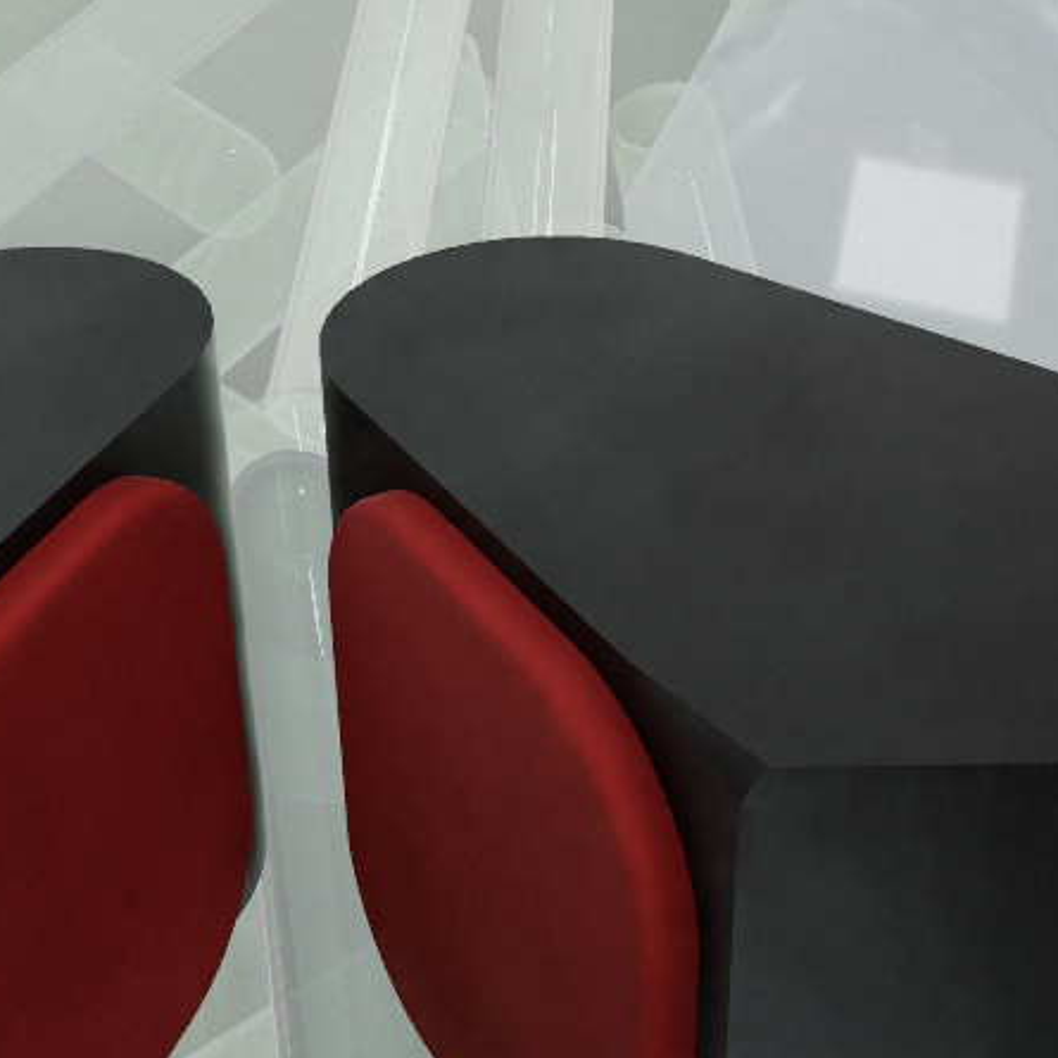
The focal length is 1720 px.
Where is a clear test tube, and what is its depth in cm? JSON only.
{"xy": [374, 193], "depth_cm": 15.5}
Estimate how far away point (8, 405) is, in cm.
8.8
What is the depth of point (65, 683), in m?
0.079
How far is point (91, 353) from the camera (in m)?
0.093
